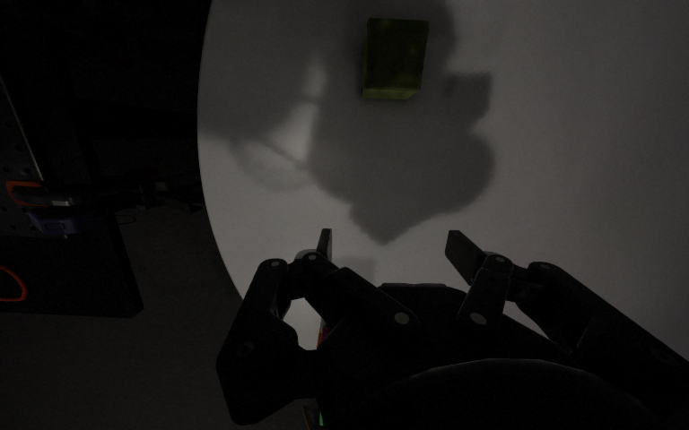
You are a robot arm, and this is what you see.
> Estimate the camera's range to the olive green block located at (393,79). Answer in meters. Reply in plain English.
Seen from the camera, the olive green block located at (393,79) lies at a depth of 0.203 meters.
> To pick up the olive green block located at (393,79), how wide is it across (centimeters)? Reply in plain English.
The width across the olive green block located at (393,79) works out to 5.5 centimeters.
